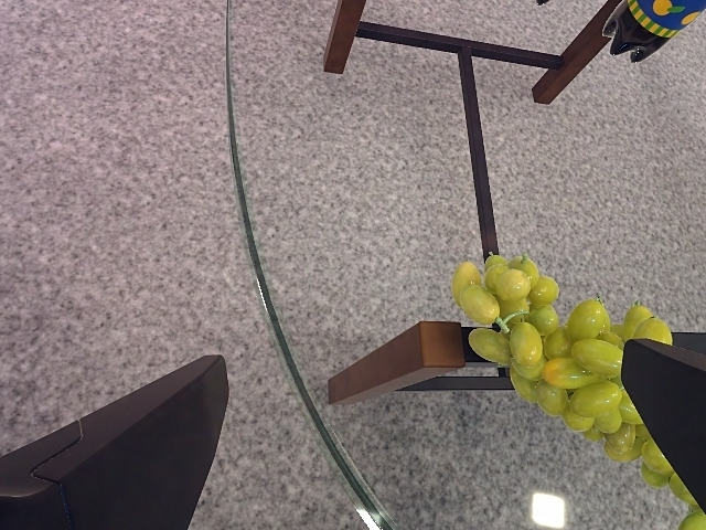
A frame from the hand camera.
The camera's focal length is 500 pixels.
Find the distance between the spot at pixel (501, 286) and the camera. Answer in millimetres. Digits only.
321

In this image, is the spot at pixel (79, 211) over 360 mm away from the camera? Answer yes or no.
yes

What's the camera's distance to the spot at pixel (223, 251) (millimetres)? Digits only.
737

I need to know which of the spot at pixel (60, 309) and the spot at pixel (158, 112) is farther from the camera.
spot at pixel (158, 112)

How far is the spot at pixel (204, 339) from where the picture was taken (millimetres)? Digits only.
688

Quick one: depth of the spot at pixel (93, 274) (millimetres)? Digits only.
682

